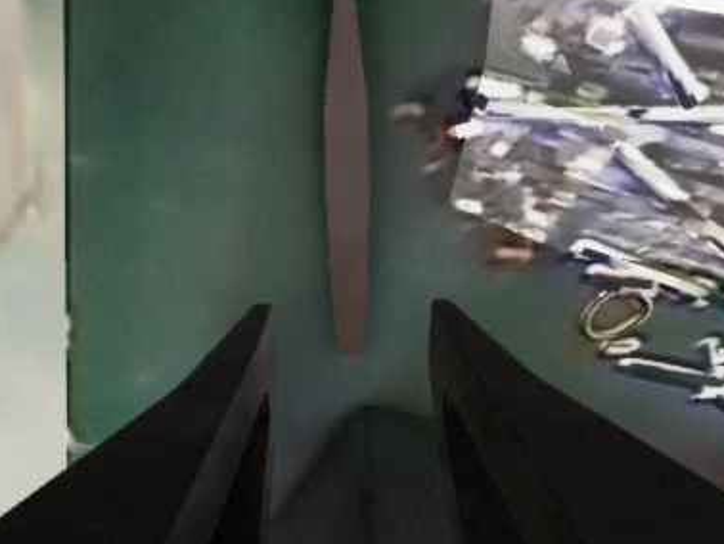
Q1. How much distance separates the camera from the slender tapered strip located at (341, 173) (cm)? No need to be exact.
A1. 15 cm

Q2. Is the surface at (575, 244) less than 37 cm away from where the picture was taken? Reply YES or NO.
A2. YES

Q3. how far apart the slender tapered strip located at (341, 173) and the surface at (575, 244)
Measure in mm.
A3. 64 mm

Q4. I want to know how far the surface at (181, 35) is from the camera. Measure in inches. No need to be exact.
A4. 5 in

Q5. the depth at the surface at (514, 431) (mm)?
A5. 69 mm

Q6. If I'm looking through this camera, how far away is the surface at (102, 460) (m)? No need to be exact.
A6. 0.06 m

